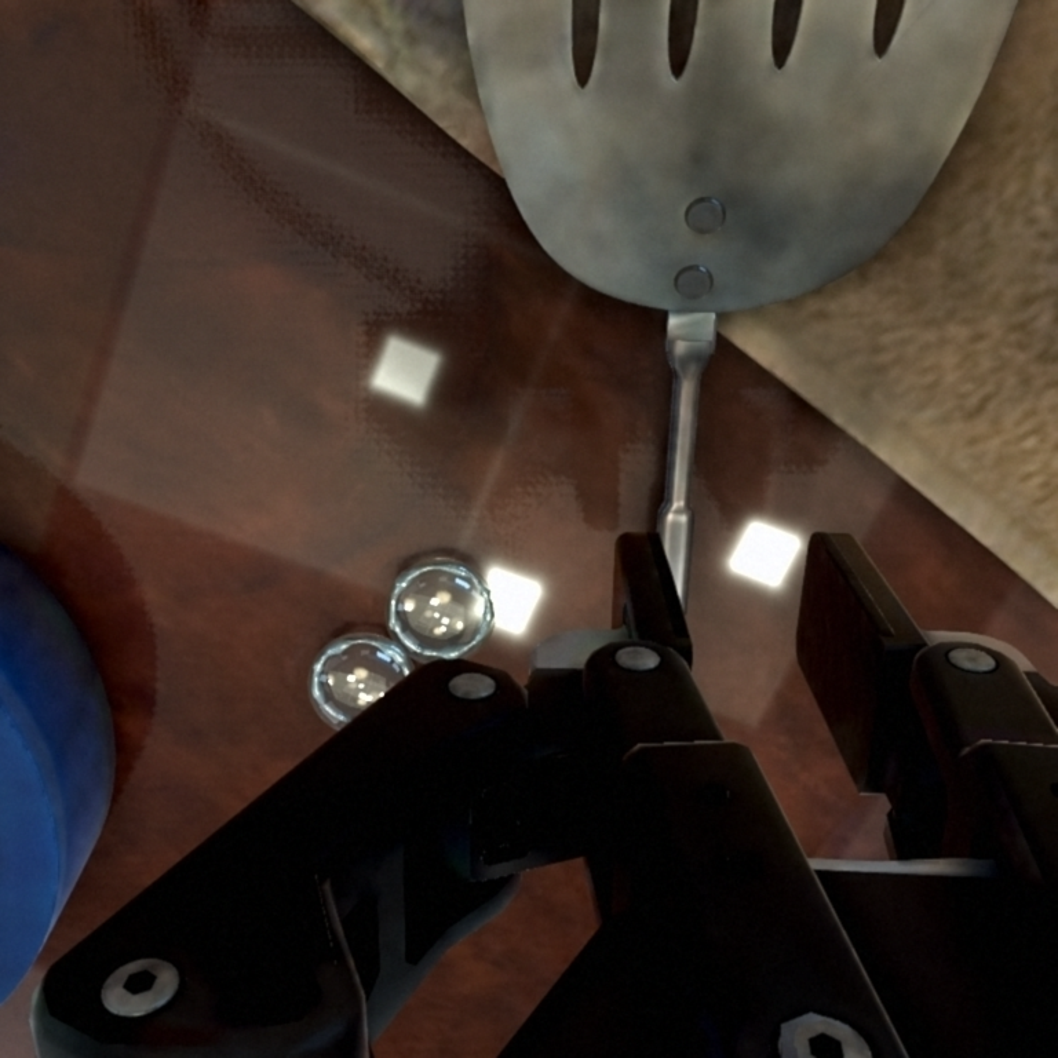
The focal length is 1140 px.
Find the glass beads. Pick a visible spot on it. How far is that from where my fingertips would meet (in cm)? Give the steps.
Where the fingertips would meet: pixel (729, 588), depth ≈ 17.2 cm
Glass beads: pixel (455, 620), depth ≈ 18.9 cm
Forward = object depth - fingertip depth = 18.9 - 17.2 = 1.7 cm
Right of the fingertips ≈ -4.3 cm
Down from the fingertips ≈ 0.6 cm
Total distance = √(forward² + right² + down²) = √(1.7² + (-4.3)² + 0.6²) = 4.7 cm
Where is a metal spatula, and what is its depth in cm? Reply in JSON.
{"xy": [710, 219], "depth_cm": 16.4}
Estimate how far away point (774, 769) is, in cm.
21.4
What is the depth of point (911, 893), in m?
0.096
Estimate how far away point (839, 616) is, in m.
0.153
